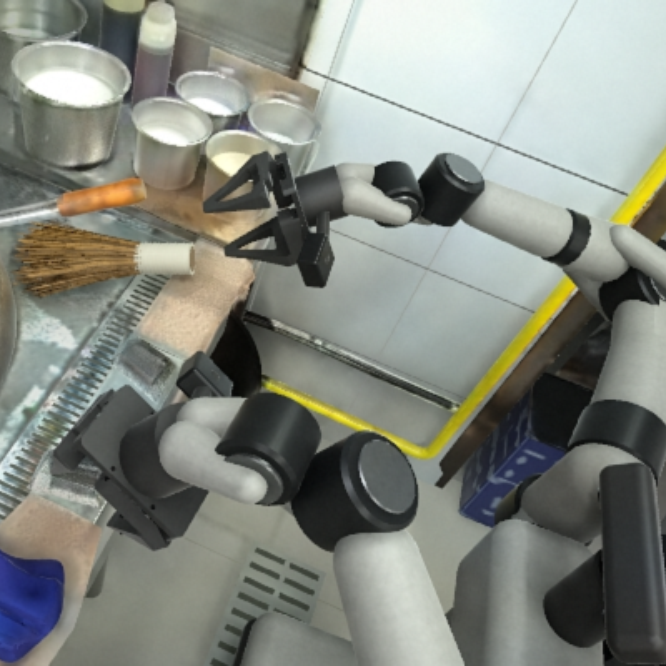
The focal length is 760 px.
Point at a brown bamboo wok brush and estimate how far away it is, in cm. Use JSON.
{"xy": [57, 243], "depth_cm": 105.9}
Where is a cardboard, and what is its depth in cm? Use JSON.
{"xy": [247, 70], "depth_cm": 127.2}
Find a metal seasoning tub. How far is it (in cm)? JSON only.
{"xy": [168, 150], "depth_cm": 113.1}
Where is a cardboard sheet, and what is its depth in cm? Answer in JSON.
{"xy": [67, 545], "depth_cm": 78.7}
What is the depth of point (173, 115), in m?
1.21
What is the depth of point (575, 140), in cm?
122.9
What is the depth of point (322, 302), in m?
1.64
